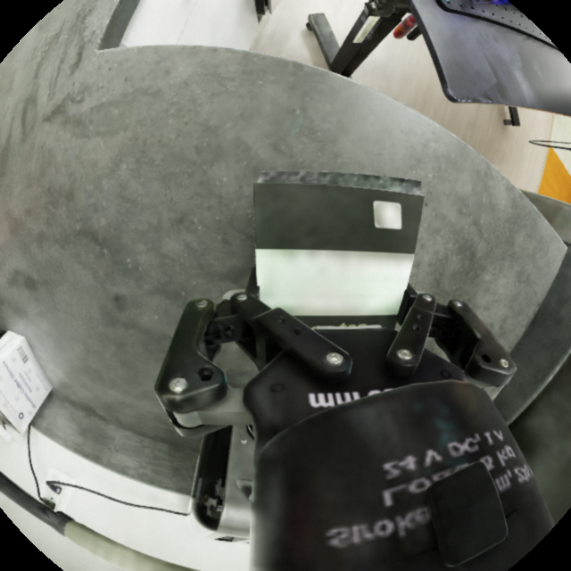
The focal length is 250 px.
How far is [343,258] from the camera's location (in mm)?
123

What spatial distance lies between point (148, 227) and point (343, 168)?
0.185 m

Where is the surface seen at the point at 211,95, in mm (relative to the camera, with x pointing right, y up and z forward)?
(-61, 156, 158)

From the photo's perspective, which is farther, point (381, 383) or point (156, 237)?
point (156, 237)

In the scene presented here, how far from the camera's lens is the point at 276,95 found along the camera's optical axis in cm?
16.1

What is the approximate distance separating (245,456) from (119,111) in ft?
1.242

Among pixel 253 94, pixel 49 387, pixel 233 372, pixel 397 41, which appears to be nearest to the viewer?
pixel 253 94

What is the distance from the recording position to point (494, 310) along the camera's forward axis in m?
0.266

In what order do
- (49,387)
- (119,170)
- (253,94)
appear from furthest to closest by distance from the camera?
(49,387), (119,170), (253,94)

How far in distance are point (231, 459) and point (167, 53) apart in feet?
1.337

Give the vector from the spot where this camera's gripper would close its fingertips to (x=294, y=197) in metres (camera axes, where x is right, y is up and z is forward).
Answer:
(-0.022, 0.031, -0.064)

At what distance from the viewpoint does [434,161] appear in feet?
0.602

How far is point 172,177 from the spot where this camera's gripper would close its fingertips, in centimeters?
15.2

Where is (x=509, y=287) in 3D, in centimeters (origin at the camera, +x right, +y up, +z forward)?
(31.5, -0.3, 24.9)

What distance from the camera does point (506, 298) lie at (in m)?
0.257

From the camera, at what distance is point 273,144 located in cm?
18.1

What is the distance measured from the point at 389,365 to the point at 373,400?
0.039m

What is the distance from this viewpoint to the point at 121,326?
10.25 inches

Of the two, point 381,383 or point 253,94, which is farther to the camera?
point 253,94

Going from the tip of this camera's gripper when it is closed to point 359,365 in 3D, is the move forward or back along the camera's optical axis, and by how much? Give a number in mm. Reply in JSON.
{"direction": "back", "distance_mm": 91}

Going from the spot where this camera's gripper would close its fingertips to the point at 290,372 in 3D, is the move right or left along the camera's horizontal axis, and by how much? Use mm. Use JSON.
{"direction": "left", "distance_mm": 25}

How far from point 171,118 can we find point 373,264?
19.8 centimetres

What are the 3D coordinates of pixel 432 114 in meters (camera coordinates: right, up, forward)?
(0.680, 0.792, 0.821)

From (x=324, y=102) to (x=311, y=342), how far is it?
189 mm

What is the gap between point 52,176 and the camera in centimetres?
17.0

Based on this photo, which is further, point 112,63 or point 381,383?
point 112,63

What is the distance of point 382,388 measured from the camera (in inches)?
2.82
